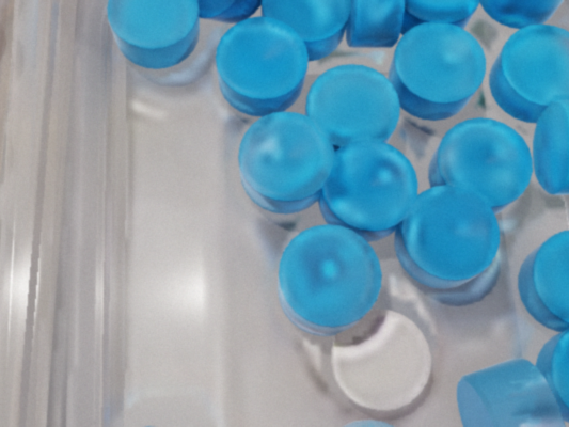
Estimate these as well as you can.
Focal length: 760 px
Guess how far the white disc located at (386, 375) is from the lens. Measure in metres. Approx. 0.142 m.
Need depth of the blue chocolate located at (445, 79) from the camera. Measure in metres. Approx. 0.154 m.
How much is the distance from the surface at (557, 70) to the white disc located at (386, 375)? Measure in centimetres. Approx. 7.1 cm.
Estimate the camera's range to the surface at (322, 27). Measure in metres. Approx. 0.156 m.
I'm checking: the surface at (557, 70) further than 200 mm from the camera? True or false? False.
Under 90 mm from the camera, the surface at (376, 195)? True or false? False.
